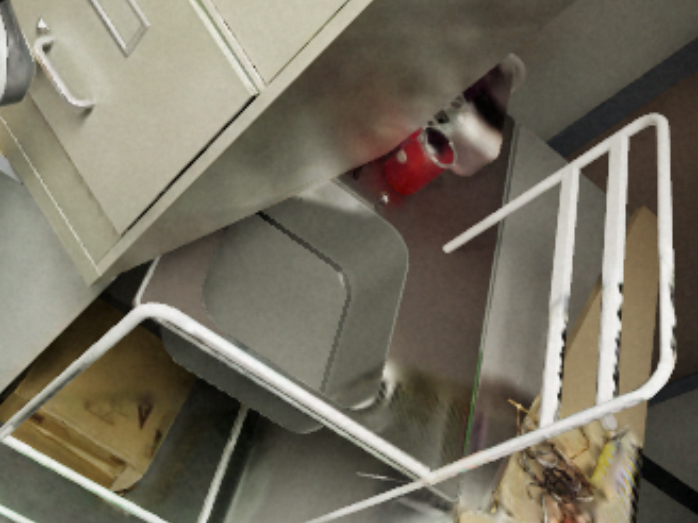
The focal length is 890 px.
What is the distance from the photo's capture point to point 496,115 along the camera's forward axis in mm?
1756

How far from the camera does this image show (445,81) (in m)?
1.338

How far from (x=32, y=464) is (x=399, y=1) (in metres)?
1.479

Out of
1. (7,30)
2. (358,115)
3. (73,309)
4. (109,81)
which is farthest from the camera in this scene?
(73,309)

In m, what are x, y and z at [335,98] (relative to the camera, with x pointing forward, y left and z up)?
(1.009, 0.016, 0.184)

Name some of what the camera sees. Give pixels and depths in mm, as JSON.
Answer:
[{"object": "red tin", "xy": [424, 162], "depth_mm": 1590}]

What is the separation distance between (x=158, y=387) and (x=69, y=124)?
106.1 cm

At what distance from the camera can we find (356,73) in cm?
95.9

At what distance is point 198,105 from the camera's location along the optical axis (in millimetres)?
909

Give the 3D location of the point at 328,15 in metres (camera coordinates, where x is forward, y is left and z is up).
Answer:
(0.790, 0.018, 0.217)

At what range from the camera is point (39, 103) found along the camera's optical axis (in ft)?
3.505

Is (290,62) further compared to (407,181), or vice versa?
(407,181)

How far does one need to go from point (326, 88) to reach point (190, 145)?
155 millimetres

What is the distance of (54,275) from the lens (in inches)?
53.69

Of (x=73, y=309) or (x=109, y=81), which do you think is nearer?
(x=109, y=81)

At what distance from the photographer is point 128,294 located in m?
2.245

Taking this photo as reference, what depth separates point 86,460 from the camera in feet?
6.315

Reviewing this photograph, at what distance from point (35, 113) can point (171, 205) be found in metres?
0.237
